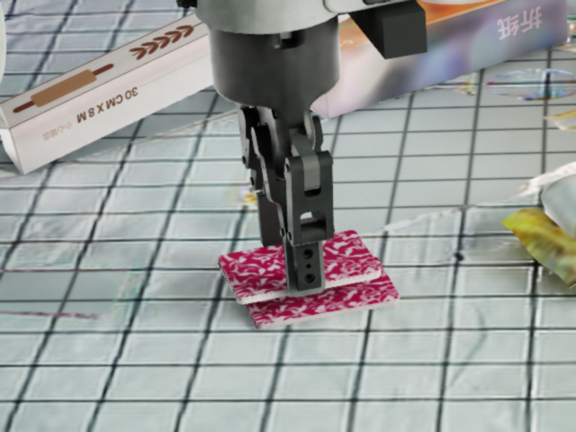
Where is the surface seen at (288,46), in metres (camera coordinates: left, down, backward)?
(0.000, -0.095, -1.275)

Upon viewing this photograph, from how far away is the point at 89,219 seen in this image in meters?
1.500

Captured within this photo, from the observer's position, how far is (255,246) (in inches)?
56.98

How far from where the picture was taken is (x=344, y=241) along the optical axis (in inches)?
54.99

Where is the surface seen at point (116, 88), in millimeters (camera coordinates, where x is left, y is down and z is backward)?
(118, -87, -1564)

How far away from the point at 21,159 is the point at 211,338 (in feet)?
0.902

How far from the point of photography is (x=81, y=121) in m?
1.565

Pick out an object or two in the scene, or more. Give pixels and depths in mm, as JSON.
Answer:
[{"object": "long white box", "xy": [89, 118], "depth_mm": 1566}, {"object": "crimson patterned slab", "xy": [263, 283], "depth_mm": 1356}]

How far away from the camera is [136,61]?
1.574 metres

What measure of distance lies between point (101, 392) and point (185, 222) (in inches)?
8.21

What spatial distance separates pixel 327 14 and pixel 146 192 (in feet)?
0.986

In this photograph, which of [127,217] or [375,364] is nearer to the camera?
[375,364]

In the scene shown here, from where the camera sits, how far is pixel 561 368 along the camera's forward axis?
1287 mm

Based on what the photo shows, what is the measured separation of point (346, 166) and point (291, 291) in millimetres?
214

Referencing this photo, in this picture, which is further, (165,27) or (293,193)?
(165,27)

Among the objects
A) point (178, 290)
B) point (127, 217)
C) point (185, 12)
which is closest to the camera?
point (178, 290)

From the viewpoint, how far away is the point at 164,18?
5.906ft

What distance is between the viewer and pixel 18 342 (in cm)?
136.3
